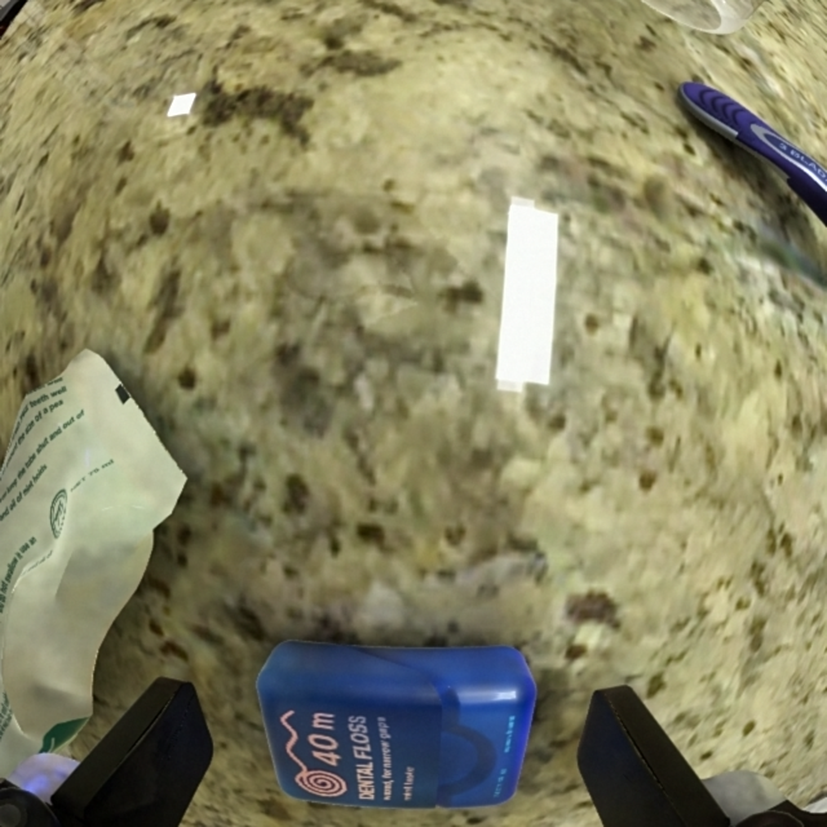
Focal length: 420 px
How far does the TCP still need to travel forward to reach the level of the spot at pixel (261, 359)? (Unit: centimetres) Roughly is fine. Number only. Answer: 1
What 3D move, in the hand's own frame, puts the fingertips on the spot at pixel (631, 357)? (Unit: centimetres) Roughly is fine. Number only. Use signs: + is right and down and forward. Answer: [5, -7, 1]
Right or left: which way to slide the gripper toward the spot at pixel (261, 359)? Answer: left
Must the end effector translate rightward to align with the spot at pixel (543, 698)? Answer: yes
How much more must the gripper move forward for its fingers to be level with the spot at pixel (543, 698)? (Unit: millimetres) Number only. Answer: 9
